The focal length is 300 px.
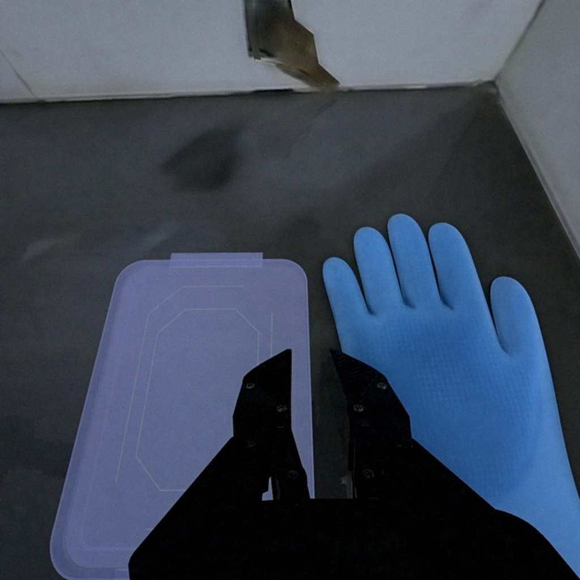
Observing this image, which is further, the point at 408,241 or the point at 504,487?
the point at 408,241

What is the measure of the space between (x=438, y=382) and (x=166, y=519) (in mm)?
174

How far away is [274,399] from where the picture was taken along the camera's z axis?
0.452 ft

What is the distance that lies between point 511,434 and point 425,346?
0.070 meters

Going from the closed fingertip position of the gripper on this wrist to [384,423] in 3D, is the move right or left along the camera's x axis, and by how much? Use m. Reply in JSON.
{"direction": "right", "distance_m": 0.025}

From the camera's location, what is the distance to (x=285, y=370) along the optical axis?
0.540 feet

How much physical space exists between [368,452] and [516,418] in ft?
0.484

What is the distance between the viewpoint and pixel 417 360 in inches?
8.03

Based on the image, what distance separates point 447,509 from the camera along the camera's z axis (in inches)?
2.67

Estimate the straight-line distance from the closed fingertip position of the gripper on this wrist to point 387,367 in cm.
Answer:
5.3

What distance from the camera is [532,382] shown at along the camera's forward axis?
0.655 ft

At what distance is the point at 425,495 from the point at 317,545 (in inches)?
2.21

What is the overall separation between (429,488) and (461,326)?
14.2cm

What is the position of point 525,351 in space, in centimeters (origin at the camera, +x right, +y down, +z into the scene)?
(16.2, 4.2, 20.6)

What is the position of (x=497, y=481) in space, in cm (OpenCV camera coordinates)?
(12.5, 11.5, 18.1)

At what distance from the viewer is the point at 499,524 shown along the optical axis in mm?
67

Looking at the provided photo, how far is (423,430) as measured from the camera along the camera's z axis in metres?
0.188

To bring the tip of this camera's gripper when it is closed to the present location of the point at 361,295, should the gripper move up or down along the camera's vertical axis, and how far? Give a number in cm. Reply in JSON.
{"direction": "up", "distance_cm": 4.7}

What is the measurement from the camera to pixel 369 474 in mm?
94

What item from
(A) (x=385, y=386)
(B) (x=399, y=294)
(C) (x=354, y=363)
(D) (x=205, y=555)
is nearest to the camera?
(D) (x=205, y=555)

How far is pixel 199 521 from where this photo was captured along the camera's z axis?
0.221ft

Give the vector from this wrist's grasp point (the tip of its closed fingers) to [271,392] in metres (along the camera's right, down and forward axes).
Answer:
(-0.021, -0.002, -0.054)

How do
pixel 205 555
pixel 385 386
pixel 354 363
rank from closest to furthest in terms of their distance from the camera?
pixel 205 555 → pixel 385 386 → pixel 354 363

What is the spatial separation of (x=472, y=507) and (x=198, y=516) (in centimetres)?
6.2

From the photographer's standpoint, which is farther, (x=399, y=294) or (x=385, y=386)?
(x=399, y=294)

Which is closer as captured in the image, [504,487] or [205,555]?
[205,555]

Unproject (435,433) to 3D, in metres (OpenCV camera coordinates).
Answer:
(0.091, 0.089, 0.187)
